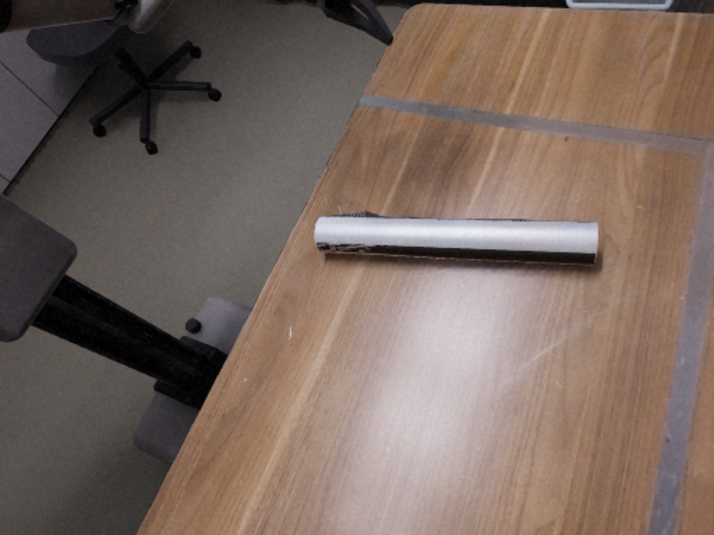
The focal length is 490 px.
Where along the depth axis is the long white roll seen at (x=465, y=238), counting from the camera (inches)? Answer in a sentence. Its depth is about 21.3 inches.
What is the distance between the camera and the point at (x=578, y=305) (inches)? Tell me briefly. About 20.4 inches from the camera.
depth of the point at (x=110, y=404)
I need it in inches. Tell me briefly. 64.2 inches, roughly.
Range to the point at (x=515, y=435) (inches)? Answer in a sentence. It's 18.8 inches away.
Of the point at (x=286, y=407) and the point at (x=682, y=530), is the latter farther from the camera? no
